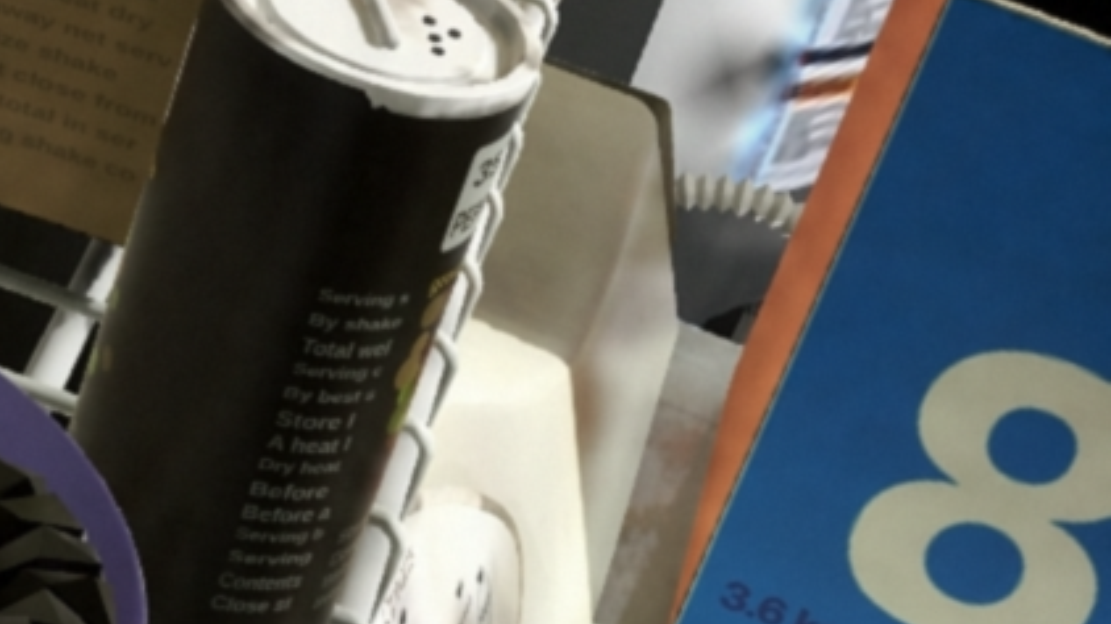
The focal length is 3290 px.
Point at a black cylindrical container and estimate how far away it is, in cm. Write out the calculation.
Location: (311, 72)
Opposite edges: (126, 240), (428, 354)
Span in pixels = √((428 − 126)² + (354 − 240)²) = 323 px
Physical span ≈ 4.0 cm
Depth = focal length × physical span / span in pixels = 3290 × 4.0 / 323 = 40.7 cm
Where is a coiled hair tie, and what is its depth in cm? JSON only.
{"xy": [27, 567], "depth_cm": 28.6}
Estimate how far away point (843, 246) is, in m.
0.906
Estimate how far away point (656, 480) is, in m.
1.060
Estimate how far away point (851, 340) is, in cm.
91.8
